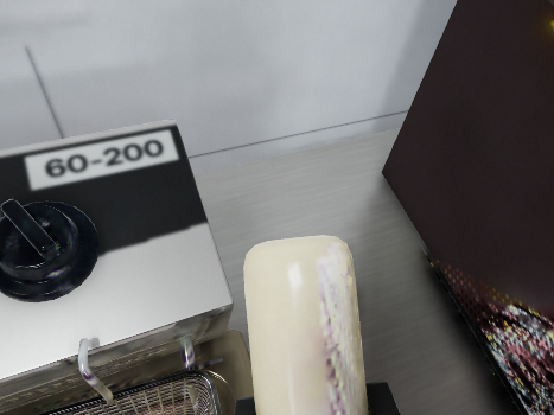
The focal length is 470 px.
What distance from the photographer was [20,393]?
0.271m

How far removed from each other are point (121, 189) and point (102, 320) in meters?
0.076

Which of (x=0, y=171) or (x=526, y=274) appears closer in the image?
(x=0, y=171)

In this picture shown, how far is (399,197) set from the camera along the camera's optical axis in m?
0.607

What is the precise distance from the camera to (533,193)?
1.294 ft

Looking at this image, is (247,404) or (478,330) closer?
(247,404)

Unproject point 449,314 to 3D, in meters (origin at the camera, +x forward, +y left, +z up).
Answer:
(0.531, -0.201, -0.125)

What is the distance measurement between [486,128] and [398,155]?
164 millimetres

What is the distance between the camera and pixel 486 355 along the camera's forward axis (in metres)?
0.508

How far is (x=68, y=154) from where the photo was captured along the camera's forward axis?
28.3 cm

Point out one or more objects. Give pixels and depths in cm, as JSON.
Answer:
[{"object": "roll", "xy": [288, 381], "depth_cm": 14.5}, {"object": "fryer basket", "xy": [208, 414], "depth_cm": 31.0}]

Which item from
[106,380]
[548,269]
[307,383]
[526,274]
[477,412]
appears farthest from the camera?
[477,412]

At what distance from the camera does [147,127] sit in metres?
0.299

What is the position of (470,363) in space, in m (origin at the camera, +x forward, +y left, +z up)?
(0.501, -0.213, -0.172)

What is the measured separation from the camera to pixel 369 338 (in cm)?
50.7

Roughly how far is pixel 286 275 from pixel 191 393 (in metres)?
0.191

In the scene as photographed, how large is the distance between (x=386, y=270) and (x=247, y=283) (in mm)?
425

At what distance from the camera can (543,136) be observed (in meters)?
0.370
